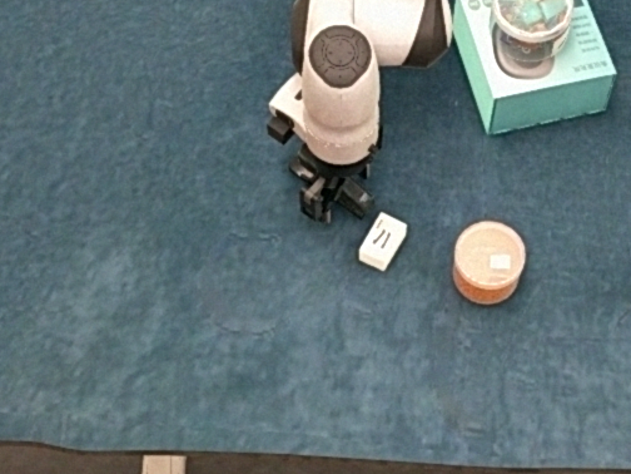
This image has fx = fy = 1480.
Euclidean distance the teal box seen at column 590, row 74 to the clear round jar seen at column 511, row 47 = 0.11 m
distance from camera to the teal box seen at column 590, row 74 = 1.89 m
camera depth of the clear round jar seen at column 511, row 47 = 1.87 m
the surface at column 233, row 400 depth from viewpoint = 1.80 m
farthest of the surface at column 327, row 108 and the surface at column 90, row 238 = The surface at column 90, row 238
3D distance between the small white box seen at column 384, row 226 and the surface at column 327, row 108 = 0.28 m
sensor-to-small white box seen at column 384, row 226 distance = 1.87 m
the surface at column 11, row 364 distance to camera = 1.82 m
